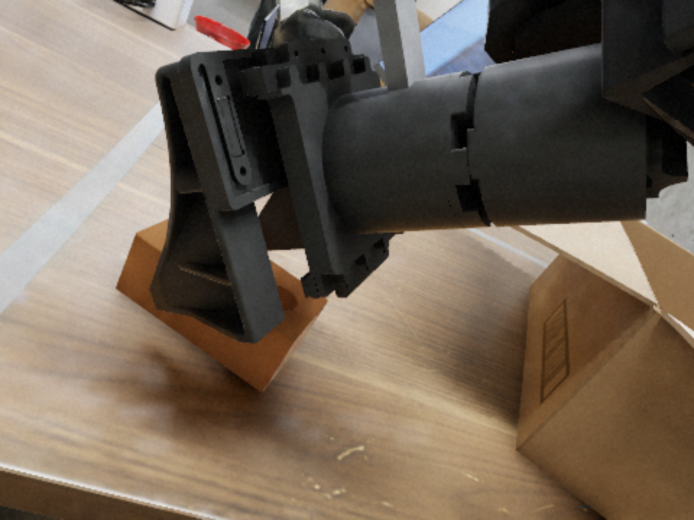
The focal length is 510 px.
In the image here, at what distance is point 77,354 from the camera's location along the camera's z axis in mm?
238

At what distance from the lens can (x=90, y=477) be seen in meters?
0.198

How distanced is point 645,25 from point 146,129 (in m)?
0.417

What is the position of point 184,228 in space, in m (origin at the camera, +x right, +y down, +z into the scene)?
(-0.067, -0.013, 0.211)

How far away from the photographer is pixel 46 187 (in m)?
0.321

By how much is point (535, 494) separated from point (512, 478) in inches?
0.68

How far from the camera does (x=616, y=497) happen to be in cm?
32.5

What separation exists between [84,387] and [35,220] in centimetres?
12.1

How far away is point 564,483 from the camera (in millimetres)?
337

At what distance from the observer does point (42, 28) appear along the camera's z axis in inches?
19.96

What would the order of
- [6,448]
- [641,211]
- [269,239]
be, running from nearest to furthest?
[641,211] → [6,448] → [269,239]

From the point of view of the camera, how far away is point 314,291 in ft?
0.658

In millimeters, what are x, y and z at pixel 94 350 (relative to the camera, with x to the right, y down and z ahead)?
(-120, 43, 244)

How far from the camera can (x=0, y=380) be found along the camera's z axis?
0.691 ft

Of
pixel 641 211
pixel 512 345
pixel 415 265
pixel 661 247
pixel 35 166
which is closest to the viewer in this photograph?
pixel 641 211

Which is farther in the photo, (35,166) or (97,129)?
(97,129)

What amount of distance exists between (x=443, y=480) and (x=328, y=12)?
1765mm

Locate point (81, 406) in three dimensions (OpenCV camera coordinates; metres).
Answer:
(-0.113, 0.063, 0.219)

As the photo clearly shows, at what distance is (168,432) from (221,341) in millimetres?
55

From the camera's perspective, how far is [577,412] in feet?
1.038

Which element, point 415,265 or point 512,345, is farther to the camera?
point 415,265

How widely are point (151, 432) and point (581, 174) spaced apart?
20.0cm

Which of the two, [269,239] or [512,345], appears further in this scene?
[512,345]
